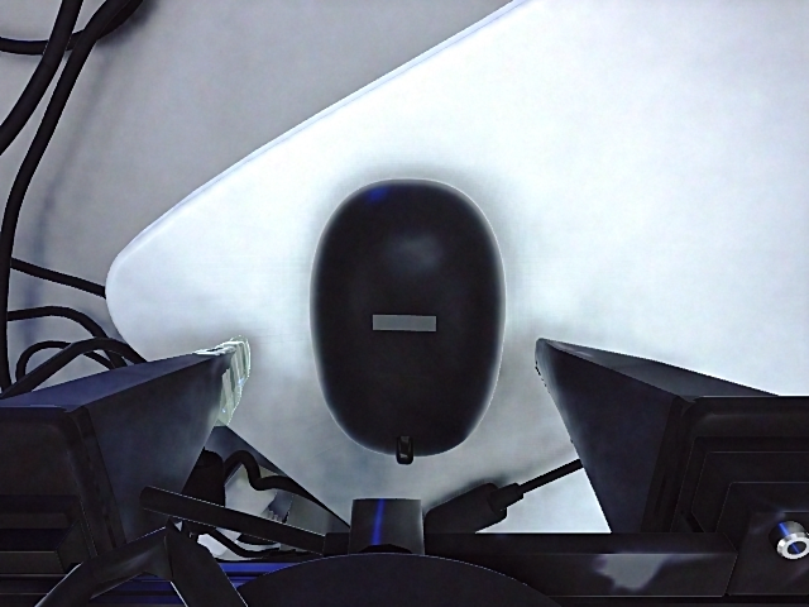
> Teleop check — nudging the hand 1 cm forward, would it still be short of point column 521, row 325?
Yes
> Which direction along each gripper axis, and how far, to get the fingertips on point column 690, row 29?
7.7 cm to the right, 8.9 cm up, 0.8 cm forward
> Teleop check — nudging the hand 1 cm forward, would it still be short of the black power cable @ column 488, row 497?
Yes
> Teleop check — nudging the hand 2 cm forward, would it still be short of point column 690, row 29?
No
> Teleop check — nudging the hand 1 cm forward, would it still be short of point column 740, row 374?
Yes
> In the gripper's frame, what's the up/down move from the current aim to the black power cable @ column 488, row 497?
8.0 cm down
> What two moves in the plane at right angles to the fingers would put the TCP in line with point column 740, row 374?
12.5 cm to the right, 2.2 cm down
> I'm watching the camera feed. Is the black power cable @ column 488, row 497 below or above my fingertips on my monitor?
Below
